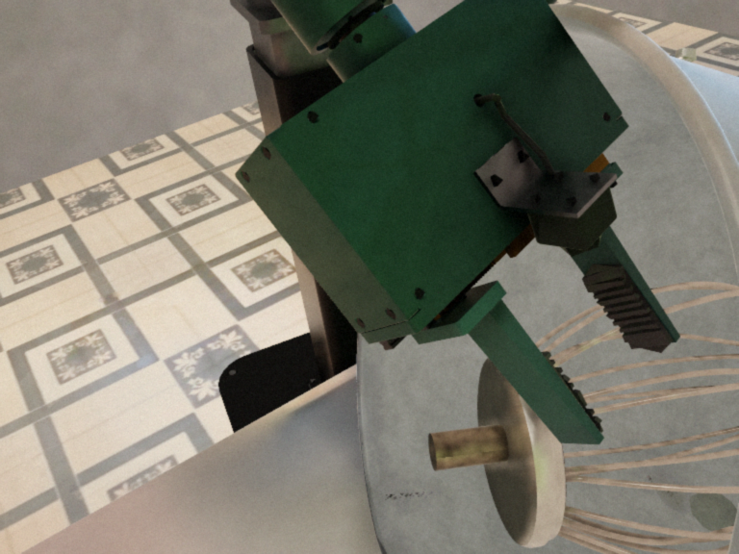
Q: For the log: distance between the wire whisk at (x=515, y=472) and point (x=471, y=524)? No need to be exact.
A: 7 cm
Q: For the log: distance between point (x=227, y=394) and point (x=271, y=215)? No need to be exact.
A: 100 cm
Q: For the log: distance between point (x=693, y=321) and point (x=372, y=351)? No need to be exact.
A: 28 cm
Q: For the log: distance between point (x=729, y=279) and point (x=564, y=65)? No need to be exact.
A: 36 cm
